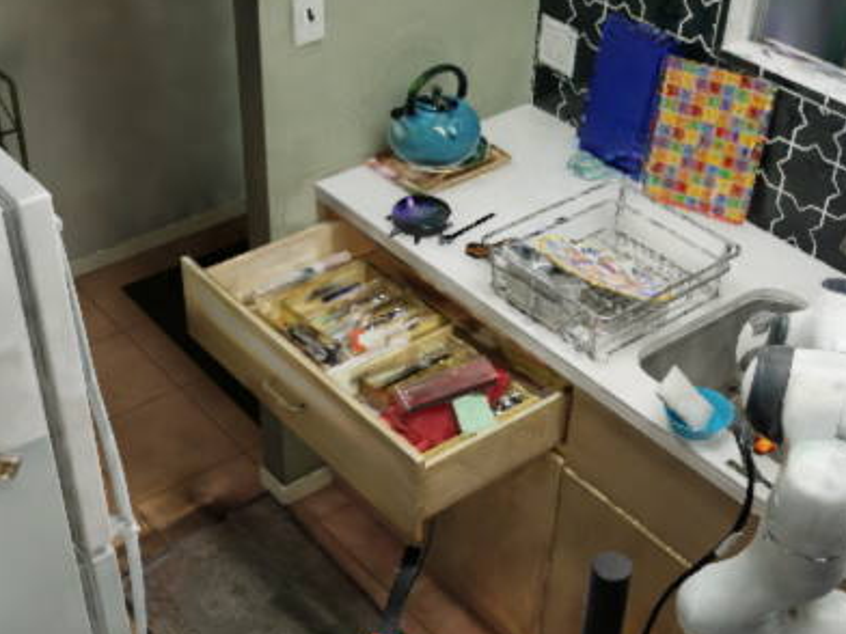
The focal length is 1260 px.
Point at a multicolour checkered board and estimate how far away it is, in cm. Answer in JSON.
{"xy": [726, 126], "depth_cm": 258.2}
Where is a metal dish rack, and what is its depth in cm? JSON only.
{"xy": [594, 320], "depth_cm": 222.2}
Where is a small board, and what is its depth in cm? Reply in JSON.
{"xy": [391, 162], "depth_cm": 282.4}
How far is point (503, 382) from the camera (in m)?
2.456
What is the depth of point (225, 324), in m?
2.597
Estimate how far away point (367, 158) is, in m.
2.868
